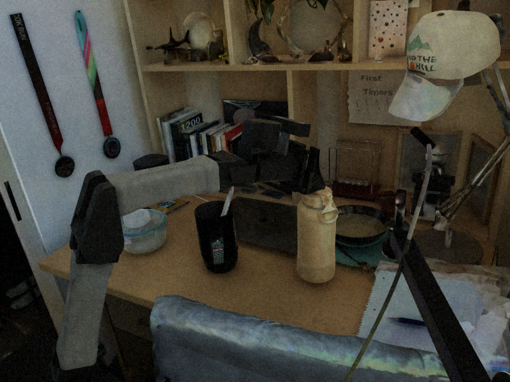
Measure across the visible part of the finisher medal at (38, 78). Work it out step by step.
True size: about 51.2 cm
Opposite edges: (19, 13), (67, 177)
Size in pixels = sqrt((67 - 19)^2 + (177 - 13)^2) = 171 px
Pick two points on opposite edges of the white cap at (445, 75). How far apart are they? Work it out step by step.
True size: about 21.9 cm
Opposite edges: (433, 119), (464, 10)
Size in pixels = sqrt((464 - 433)^2 + (119 - 10)^2) = 113 px
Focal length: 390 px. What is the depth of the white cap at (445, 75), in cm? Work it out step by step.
Depth = focal length * true size / size in pixels = 390 * 21.9 / 113 = 75.6 cm
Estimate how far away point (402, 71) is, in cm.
122.4
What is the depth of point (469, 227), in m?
1.14
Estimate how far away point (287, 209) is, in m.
1.31
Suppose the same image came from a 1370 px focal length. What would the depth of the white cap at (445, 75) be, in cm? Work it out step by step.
Depth = focal length * true size / size in pixels = 1370 * 21.9 / 113 = 265.5 cm
